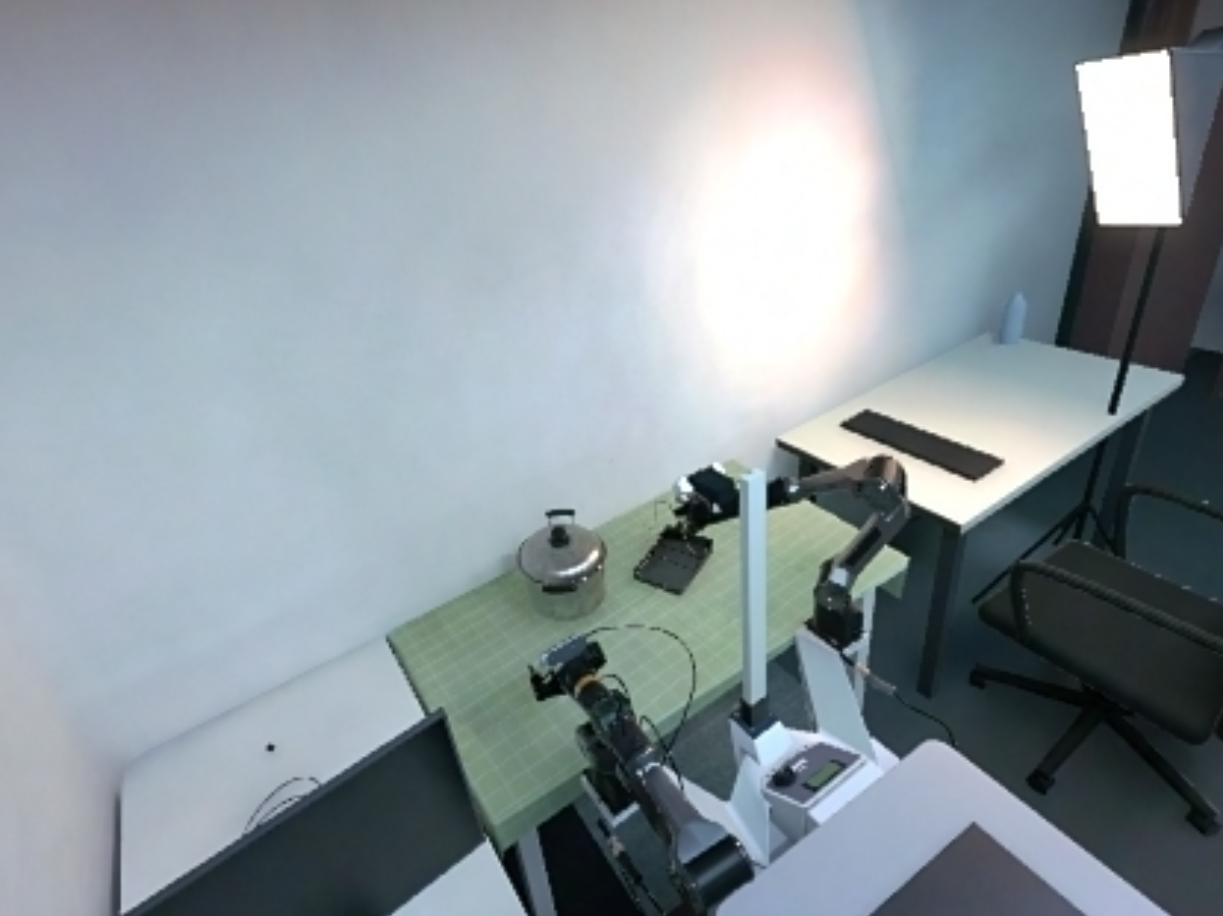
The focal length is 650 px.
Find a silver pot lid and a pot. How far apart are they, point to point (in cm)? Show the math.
Silver pot lid: pixel (537, 561), depth ≈ 156.8 cm
Pot: pixel (555, 602), depth ≈ 156.3 cm
Offset in the image plane ≈ 10.6 cm
Depth offset = 156.8 − 156.3 = 0.5 cm
Total distance = √(offset in the image plane² + depth offset²) = √(10.6² + 0.5²) = 10.6 cm
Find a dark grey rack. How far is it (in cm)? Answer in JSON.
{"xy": [661, 564], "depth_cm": 171.8}
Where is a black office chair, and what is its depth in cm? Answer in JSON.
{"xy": [1218, 687], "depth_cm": 151.6}
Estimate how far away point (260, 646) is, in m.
1.495
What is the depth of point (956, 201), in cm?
225.7
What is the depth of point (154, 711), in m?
1.420
